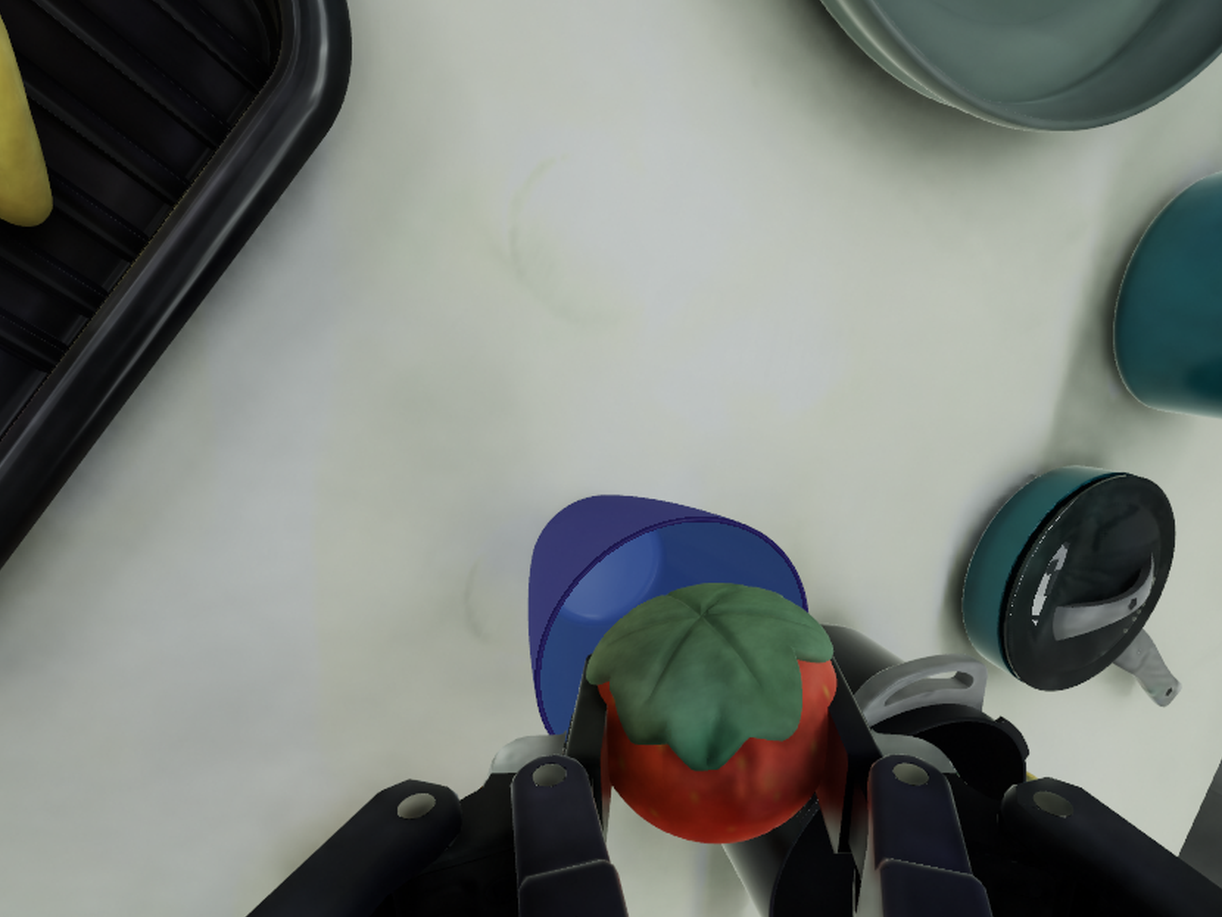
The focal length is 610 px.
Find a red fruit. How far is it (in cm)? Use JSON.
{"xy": [677, 755], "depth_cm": 10.5}
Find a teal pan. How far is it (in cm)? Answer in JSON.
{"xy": [1082, 617], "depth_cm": 28.4}
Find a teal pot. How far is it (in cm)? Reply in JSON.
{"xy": [1203, 315], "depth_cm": 25.1}
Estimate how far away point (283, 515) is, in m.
0.187
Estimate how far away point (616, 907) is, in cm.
6.8
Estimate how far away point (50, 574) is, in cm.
17.0
